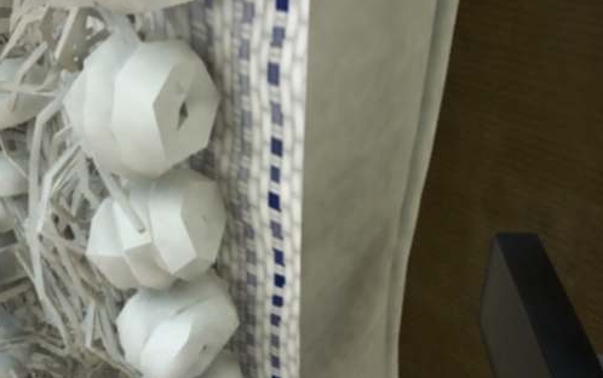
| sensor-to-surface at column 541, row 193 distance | 30.3 centimetres. |
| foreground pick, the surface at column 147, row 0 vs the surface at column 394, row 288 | The surface at column 147, row 0. |
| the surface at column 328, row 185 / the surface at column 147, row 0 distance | 3.7 centimetres. |
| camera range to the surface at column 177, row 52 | 8.8 centimetres. |
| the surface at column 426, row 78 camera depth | 13.5 centimetres. |
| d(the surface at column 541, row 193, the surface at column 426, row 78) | 18.3 centimetres. |
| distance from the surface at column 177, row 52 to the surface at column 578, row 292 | 25.3 centimetres. |
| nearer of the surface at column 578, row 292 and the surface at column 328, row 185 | The surface at column 328, row 185. |
